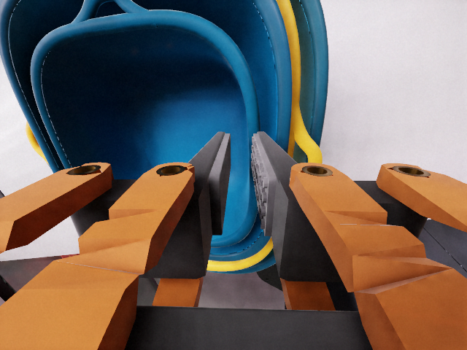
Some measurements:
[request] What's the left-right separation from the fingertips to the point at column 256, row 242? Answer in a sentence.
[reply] Relative to the jaws, the side-to-side position of the point at column 256, row 242 is 1.4 cm right.
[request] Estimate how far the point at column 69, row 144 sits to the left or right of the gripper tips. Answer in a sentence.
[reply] In the left-right direction, the point at column 69, row 144 is displaced from the claw by 15.2 cm left.
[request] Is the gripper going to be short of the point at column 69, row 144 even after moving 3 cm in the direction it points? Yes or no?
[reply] yes
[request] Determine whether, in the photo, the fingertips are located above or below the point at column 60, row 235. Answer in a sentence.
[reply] The fingertips appear above the point at column 60, row 235 in the photo.
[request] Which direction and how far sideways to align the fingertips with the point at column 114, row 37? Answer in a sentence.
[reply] Compared with the fingertips, the point at column 114, row 37 sits off to the side by 8.2 cm left.
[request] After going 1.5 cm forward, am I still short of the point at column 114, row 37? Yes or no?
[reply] yes
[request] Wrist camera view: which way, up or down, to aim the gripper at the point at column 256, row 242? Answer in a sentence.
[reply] In the camera picture, the jaws need to travel toward the point at column 256, row 242 by going down.
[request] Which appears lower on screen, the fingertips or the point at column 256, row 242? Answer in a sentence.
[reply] The point at column 256, row 242 is lower in the image.
